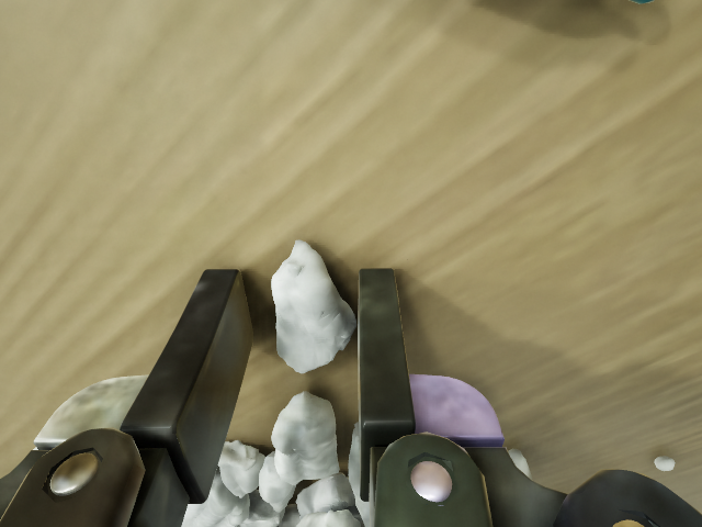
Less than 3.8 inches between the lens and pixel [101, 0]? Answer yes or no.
yes
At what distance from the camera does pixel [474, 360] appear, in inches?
3.8 inches
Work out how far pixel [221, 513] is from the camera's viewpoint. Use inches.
4.7 inches
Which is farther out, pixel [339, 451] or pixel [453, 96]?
pixel [339, 451]
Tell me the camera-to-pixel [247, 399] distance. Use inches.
4.2 inches
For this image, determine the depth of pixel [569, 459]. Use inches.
4.8 inches
